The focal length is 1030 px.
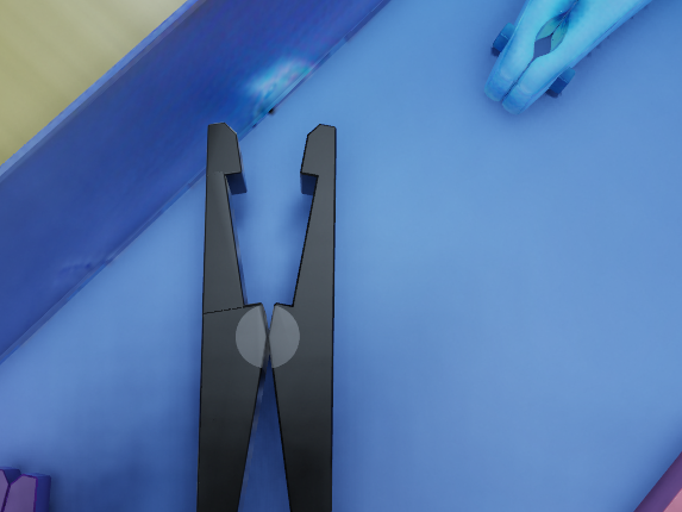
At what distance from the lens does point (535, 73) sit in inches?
7.18

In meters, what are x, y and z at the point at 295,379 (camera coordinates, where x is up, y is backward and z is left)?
(-0.017, -0.143, 0.006)

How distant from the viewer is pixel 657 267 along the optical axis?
18.9 cm

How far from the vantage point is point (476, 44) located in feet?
0.64

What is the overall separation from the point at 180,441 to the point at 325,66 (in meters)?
0.07

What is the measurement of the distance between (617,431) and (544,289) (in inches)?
1.11

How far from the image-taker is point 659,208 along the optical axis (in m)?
0.19

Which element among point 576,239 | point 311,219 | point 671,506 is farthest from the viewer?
point 576,239

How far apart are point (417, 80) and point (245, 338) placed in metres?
0.07

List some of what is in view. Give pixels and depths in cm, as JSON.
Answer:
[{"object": "black peg", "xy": [231, 445], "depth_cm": 14.1}, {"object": "blue clip", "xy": [533, 22], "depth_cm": 18.4}]

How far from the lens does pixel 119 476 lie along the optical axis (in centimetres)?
17.2

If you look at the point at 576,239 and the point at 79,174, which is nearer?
the point at 79,174

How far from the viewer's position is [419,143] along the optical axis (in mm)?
189

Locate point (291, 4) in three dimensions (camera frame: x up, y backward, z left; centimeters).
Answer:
(4.2, -17.2, 0.8)

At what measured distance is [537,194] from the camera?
189 mm

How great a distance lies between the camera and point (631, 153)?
0.632 ft

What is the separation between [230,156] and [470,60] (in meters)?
0.06

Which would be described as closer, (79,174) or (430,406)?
(79,174)
